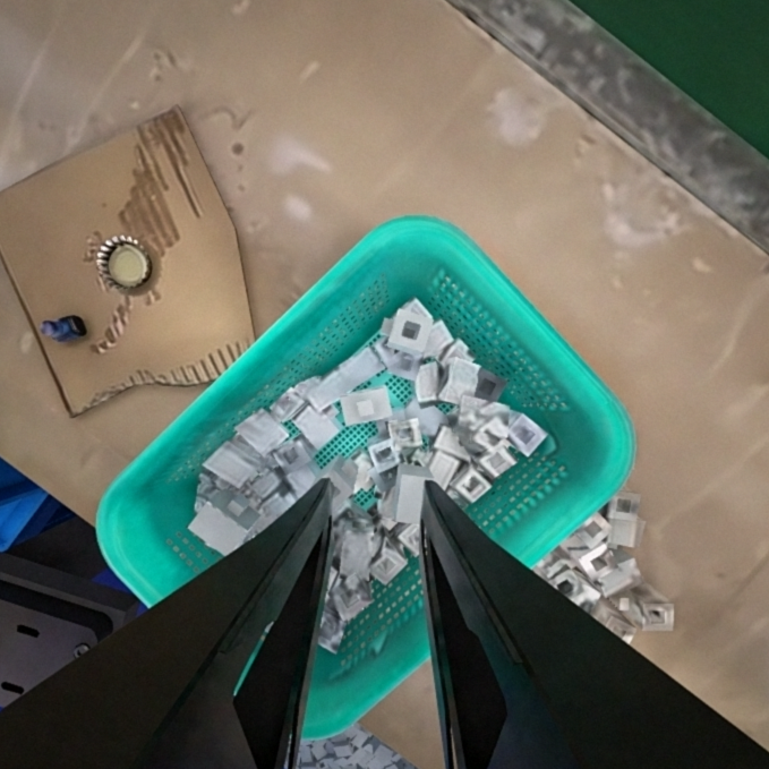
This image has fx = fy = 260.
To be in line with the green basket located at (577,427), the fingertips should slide 0.10 metres right.
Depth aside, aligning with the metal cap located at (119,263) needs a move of 0.16 metres left and 0.08 metres up.
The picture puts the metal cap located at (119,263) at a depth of 0.16 metres.
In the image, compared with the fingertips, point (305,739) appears lower.
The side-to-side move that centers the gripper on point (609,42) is 0.14 metres right.
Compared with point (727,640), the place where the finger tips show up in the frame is higher.
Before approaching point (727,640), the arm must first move 0.23 metres right and 0.15 metres down.
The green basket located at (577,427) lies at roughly 0.13 metres from the camera.
